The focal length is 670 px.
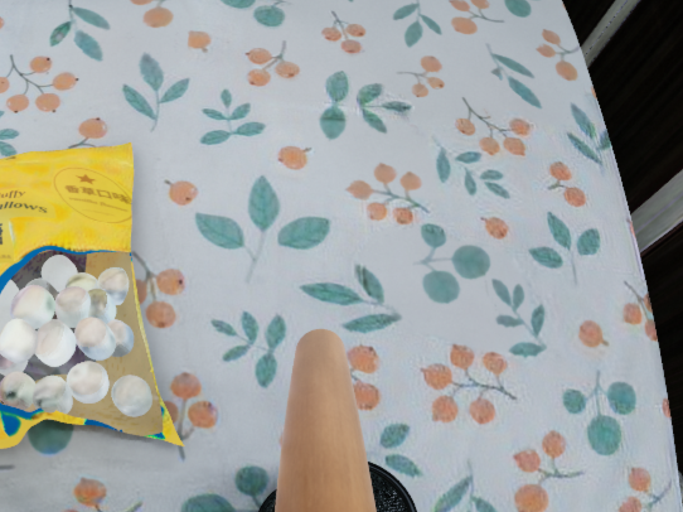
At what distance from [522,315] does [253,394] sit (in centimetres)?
23.4

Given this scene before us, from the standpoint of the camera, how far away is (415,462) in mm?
482

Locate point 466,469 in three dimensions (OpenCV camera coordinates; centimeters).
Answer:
(9.6, 16.3, 48.8)

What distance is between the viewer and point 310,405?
0.222m

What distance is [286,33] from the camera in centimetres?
62.3

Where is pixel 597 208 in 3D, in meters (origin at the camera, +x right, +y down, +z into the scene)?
(0.249, -0.044, 0.617)

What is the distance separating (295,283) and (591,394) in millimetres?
267

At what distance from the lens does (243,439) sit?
0.462m

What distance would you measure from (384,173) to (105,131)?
245mm

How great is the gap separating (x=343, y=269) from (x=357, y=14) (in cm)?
28.5

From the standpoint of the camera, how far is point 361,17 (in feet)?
2.149

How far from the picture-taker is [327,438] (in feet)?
0.628

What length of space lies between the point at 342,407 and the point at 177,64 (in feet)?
1.472

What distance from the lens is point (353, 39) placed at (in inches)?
25.17

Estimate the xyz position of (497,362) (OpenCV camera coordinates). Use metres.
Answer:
(0.126, 0.087, 0.530)

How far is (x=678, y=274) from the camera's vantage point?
94.0cm

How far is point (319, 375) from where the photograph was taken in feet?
0.845
